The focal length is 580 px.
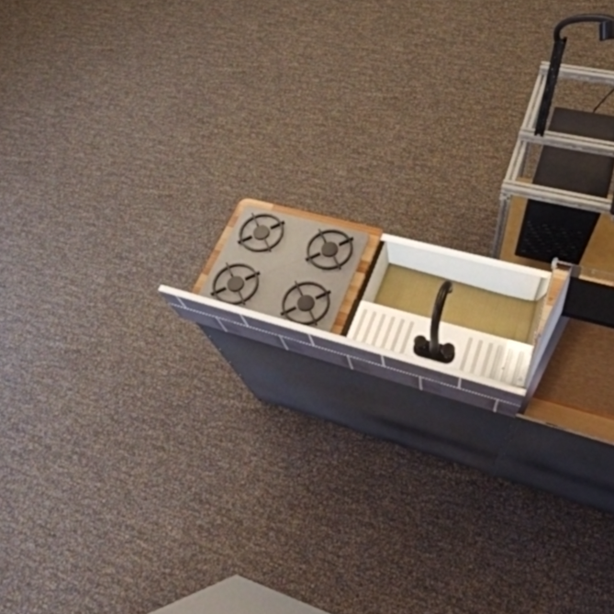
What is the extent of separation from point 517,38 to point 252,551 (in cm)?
192.0

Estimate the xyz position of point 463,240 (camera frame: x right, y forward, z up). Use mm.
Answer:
(471, 1719, 200)

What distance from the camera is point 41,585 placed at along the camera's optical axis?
1.470m

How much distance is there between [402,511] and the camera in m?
1.383

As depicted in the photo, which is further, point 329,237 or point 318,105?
point 318,105

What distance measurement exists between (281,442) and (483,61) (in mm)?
1507

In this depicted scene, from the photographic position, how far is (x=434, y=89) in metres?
2.030

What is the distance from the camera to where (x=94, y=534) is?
1.506 m

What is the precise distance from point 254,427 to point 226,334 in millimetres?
467

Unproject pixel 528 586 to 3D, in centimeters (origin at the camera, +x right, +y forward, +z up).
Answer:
(50.3, 125.2, -63.4)

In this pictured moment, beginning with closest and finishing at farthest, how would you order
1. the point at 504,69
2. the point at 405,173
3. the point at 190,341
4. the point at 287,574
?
the point at 287,574 < the point at 190,341 < the point at 405,173 < the point at 504,69

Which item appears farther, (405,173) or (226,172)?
(226,172)

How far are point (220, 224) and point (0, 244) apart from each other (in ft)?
2.507

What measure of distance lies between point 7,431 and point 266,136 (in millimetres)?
1241

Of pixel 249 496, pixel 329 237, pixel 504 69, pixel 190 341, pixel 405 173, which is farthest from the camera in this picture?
pixel 504 69

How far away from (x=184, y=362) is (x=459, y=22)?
62.94 inches

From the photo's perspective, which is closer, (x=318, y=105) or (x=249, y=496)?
(x=249, y=496)

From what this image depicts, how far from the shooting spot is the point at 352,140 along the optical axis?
6.513 feet

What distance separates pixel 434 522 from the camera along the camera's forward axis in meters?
1.357

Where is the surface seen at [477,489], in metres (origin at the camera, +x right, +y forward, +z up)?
(0.420, 1.373, -0.448)

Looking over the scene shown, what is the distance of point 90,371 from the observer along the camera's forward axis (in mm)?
1743

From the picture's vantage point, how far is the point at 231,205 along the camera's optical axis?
194.7 cm

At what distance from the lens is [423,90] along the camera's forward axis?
203.8cm
